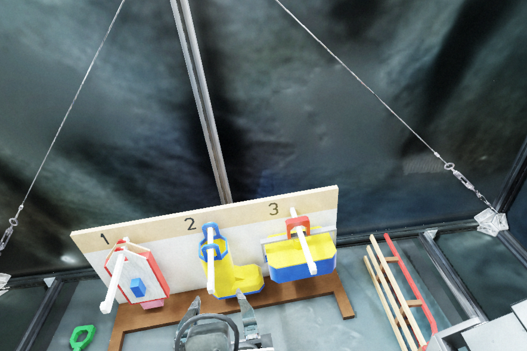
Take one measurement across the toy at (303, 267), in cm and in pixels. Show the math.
Physical size ≈ 12.0 cm
Edges: (270, 273), (336, 262)
Size in the image = √((336 - 270)² + (273 - 262)²) = 67 px
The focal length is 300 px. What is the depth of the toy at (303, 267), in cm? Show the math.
Distance = focal length × physical size / size in the image = 300 × 12.0 / 67 = 53.7 cm
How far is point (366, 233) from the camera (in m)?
0.710
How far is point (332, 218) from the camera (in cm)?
57.6
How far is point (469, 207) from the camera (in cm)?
69.2
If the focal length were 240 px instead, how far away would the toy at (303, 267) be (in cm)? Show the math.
Distance = focal length × physical size / size in the image = 240 × 12.0 / 67 = 43.0 cm
